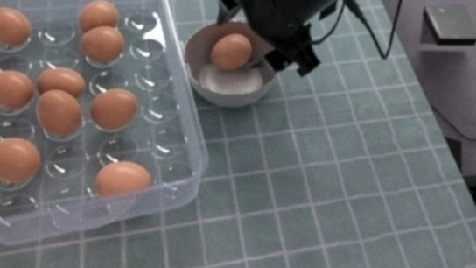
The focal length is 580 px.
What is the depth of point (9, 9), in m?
0.686
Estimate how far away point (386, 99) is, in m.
0.724
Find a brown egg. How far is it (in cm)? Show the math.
Pixel: (233, 57)
Edge pixels: (216, 67), (245, 38)
Apparent span = sqrt((245 - 216)^2 + (67 - 38)^2) = 41 px
Real span ≈ 5.1 cm
Depth = focal length * real span / apparent span = 580 * 5.1 / 41 = 72.1 cm
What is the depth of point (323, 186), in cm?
63.4
